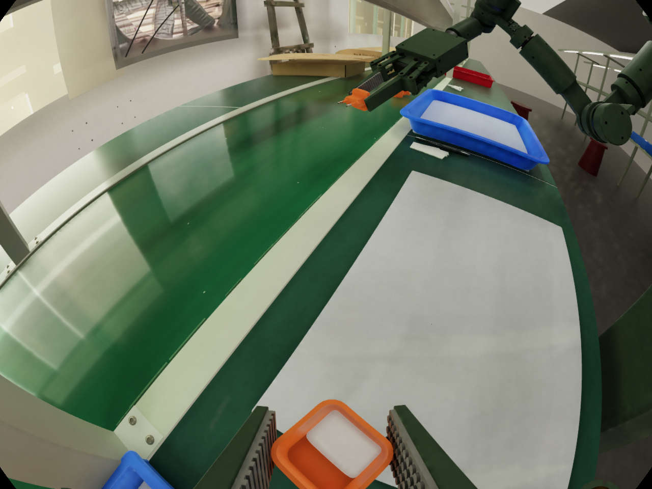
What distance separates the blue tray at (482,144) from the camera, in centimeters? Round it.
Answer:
46
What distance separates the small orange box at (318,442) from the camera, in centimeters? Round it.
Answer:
8
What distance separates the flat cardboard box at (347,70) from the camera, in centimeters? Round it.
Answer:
104
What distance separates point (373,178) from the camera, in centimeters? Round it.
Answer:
40
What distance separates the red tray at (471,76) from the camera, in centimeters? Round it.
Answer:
134
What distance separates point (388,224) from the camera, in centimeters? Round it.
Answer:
32
